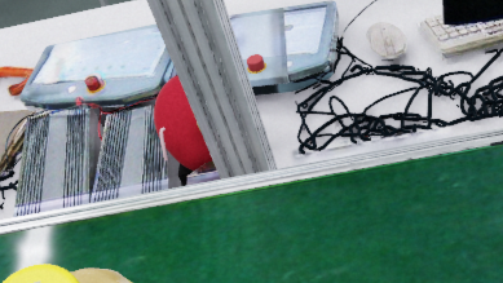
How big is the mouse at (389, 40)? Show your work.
True size ≈ 7.3 cm
Edges: (367, 40), (406, 40)
Apparent size = 406 - 367 = 39 px
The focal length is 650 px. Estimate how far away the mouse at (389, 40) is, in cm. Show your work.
Distance = focal length · true size / apparent size = 650 · 7.3 / 39 = 121.7 cm
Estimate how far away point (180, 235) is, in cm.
59.1
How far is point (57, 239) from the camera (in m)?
0.619
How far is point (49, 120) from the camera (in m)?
1.165
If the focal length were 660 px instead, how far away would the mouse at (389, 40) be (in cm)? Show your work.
Distance = focal length · true size / apparent size = 660 · 7.3 / 39 = 123.5 cm
